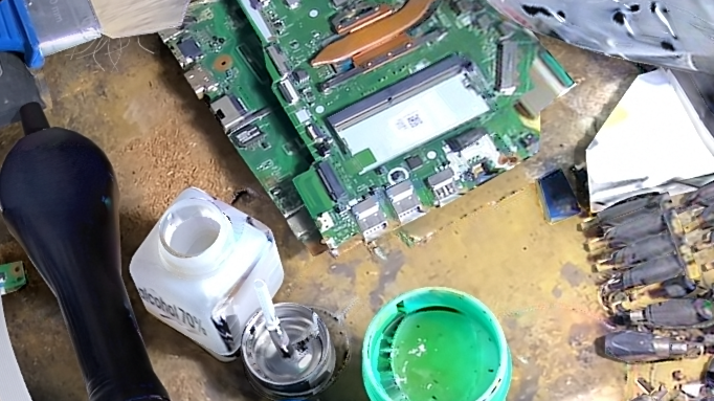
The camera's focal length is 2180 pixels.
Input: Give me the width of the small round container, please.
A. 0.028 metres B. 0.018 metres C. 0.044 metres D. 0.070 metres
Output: C
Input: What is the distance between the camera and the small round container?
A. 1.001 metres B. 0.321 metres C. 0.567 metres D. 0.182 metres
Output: A
